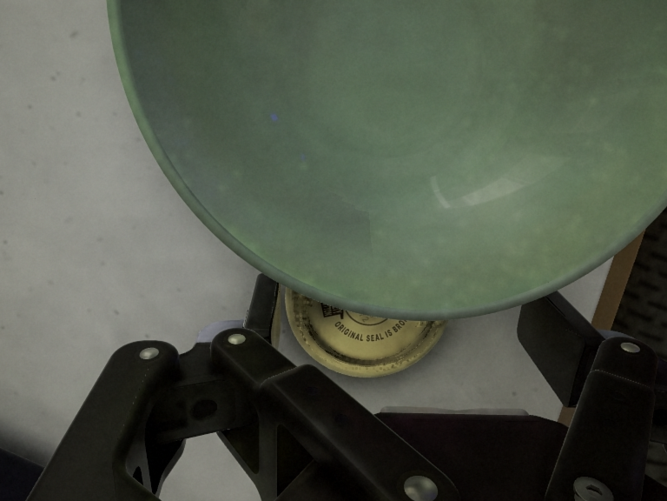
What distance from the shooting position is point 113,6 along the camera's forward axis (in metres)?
0.106

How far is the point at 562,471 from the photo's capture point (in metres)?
0.076

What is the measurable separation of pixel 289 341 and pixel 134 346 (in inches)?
3.90

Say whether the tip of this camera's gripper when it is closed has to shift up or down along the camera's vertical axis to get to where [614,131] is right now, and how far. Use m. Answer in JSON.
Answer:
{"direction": "up", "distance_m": 0.048}

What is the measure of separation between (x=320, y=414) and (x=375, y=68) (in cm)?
13.6

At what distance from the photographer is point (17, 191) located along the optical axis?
0.185 metres

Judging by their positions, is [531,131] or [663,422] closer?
[663,422]

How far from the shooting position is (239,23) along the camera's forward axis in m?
0.160

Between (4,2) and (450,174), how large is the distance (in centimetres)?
17.0

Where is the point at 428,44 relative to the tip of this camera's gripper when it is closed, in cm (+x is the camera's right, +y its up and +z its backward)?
(1.3, 8.8, -0.8)

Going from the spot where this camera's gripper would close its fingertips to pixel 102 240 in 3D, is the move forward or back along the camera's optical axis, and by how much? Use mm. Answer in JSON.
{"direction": "forward", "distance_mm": 19}

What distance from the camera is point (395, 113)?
184mm

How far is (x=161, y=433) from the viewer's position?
109mm

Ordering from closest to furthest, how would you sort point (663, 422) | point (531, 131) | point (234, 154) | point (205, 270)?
point (663, 422) < point (234, 154) < point (531, 131) < point (205, 270)

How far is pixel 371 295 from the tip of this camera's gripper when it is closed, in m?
0.045

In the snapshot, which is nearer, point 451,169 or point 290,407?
point 290,407

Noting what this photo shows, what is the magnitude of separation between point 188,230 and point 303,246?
0.071 metres

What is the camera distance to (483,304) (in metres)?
0.125

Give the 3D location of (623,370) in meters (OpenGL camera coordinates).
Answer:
(0.064, -0.026, -0.108)

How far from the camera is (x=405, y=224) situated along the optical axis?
17.1 centimetres

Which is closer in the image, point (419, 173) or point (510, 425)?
point (510, 425)

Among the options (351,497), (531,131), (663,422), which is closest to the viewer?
(351,497)

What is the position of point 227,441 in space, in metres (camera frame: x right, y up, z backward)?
(-0.025, -0.045, -0.115)

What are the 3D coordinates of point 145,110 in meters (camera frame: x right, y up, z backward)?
(-0.043, 0.032, -0.112)

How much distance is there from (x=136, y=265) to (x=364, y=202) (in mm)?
93

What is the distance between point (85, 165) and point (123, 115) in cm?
2.4

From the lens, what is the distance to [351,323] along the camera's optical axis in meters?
0.193
